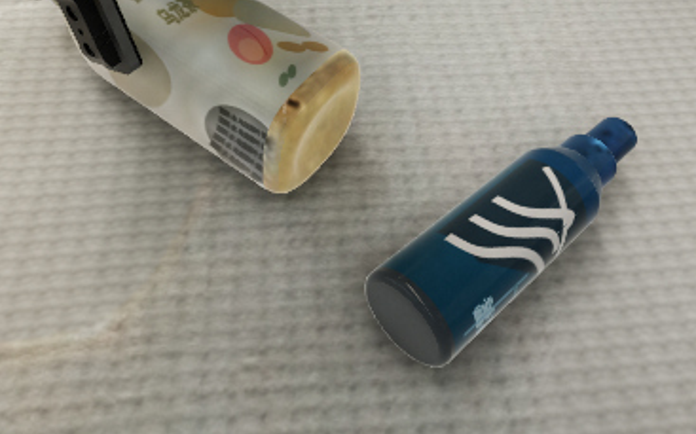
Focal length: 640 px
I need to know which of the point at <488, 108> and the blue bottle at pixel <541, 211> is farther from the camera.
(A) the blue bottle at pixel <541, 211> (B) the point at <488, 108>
(B) the point at <488, 108>

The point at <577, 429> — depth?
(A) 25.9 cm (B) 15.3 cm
(A) 25.9 cm

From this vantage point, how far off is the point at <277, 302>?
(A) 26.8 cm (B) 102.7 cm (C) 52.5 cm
(A) 26.8 cm

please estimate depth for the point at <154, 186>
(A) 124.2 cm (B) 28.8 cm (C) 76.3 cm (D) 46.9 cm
(B) 28.8 cm

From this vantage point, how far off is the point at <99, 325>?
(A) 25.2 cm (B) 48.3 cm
(A) 25.2 cm

